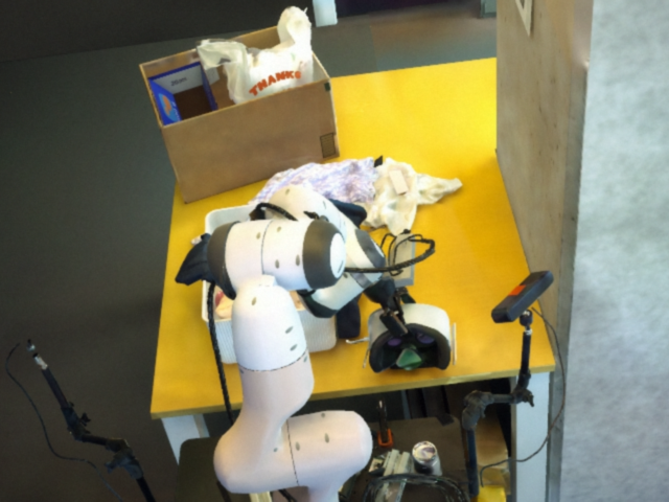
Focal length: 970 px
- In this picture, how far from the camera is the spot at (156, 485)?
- 2.97 m.
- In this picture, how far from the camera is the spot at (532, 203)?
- 2.19 m.
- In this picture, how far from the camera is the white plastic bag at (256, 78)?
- 2.55 m.
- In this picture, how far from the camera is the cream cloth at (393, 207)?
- 2.55 m.
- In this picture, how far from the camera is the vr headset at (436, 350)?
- 2.09 m.
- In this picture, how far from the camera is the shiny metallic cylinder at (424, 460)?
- 1.90 m.
